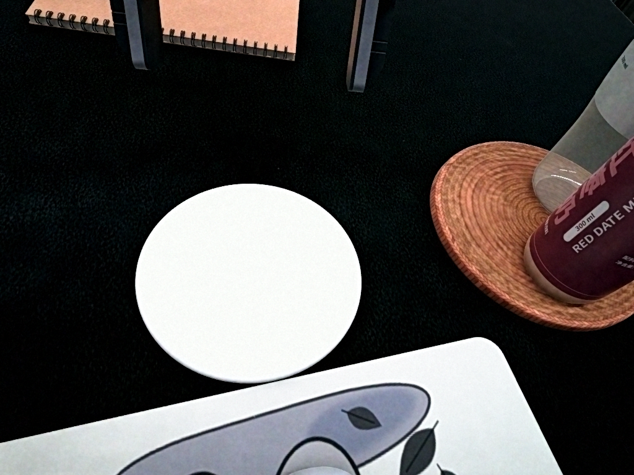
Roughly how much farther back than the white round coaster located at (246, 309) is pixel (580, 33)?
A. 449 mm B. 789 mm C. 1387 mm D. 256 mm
D
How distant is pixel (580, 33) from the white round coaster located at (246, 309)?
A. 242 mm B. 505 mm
B
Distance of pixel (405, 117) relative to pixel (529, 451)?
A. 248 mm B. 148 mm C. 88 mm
A
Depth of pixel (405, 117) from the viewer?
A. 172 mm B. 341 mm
B
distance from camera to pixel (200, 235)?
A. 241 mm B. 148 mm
A
